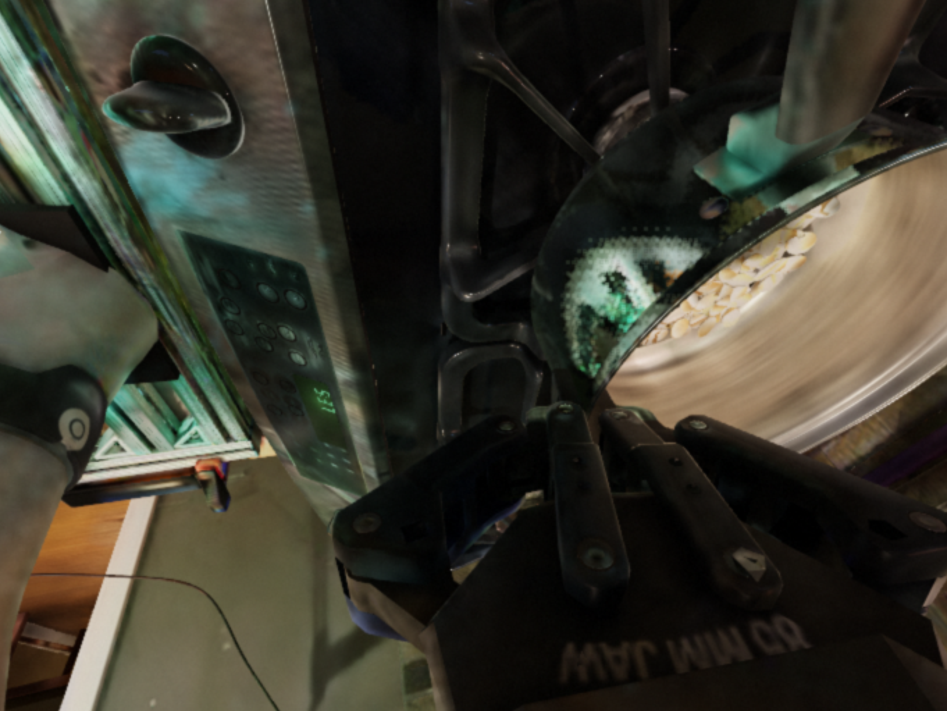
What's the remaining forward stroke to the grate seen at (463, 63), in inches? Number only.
1.0
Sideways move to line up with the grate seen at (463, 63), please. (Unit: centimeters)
left by 4.2
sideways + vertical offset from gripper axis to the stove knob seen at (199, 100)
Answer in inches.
left by 6.1, then up by 4.3
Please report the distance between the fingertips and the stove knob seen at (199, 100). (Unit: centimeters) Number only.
19.7
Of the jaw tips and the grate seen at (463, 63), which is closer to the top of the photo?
the grate seen at (463, 63)
